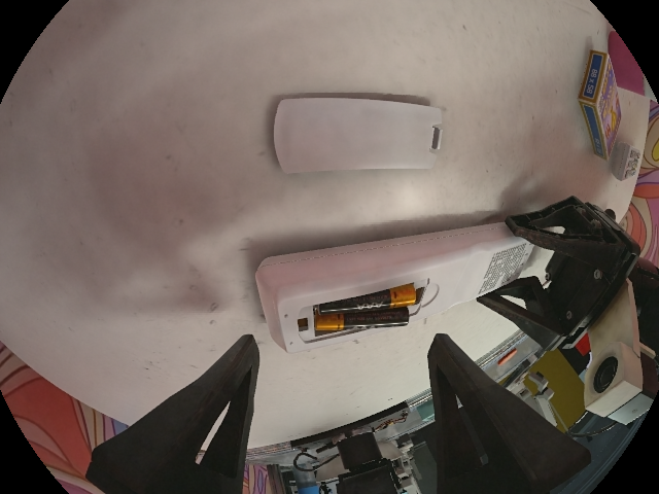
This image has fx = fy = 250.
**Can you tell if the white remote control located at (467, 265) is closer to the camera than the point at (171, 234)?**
Nope.

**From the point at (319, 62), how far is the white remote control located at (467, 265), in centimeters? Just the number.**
11.2

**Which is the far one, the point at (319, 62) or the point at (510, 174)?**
point at (510, 174)

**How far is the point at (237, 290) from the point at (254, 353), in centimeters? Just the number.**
3.0

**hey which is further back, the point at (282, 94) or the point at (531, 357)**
point at (531, 357)

